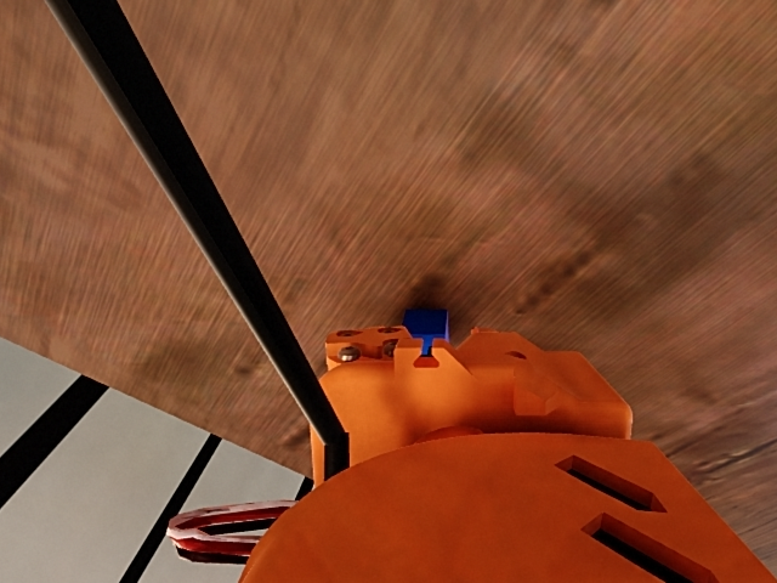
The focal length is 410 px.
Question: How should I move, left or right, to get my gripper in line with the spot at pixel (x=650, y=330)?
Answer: right

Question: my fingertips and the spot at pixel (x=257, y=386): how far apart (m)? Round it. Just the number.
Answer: 0.11

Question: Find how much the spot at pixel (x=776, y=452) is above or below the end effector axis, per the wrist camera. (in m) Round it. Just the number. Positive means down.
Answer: 0.08

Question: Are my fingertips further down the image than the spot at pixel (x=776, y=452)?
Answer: no

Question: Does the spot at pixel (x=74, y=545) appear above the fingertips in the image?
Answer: no

